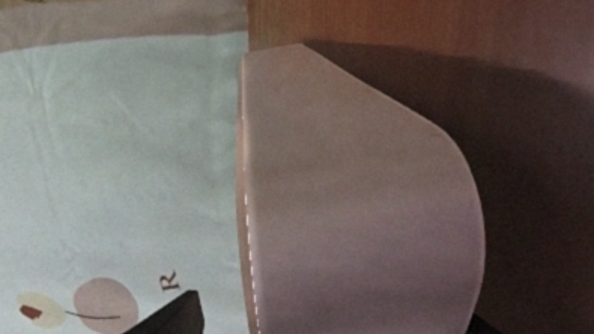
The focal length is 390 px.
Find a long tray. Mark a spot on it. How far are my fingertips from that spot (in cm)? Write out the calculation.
Where the fingertips would meet: at (311, 307), depth ≈ 10.9 cm
Long tray: at (340, 208), depth ≈ 6.8 cm
Forward = object depth - fingertip depth = 6.8 - 10.9 = -4.1 cm
Right of the fingertips ≈ 0.5 cm
Down from the fingertips ≈ -3.1 cm
Distance = sqrt(forward^2 + right^2 + down^2) = sqrt((-4.1)^2 + 0.5^2 + (-3.1)^2) = 5.2 cm
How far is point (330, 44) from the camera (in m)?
0.232
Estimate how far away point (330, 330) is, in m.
0.070
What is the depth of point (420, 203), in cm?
6.7
